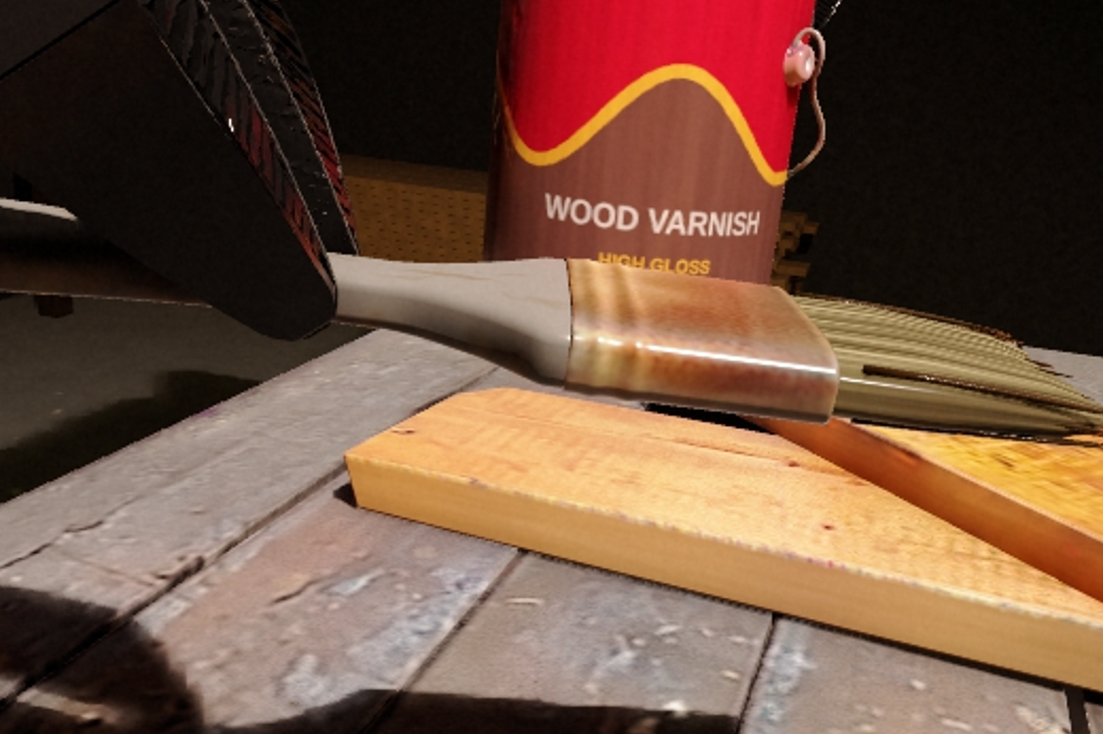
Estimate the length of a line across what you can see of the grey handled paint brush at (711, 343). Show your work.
True size ≈ 11.4 cm
Endpoints: (339, 294), (1079, 393)
Size in pixels = √((1079 − 339)² + (393 − 294)²) = 747 px
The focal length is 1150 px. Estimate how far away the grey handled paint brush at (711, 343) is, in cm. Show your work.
Distance = focal length × true size ÷ size in pixels = 1150 × 11.4 ÷ 747 = 17.6 cm
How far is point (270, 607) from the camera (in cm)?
32.1
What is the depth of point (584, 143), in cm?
57.0
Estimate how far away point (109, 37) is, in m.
0.136
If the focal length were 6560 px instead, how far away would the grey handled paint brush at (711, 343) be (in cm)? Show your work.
Distance = focal length × true size ÷ size in pixels = 6560 × 11.4 ÷ 747 = 100.1 cm
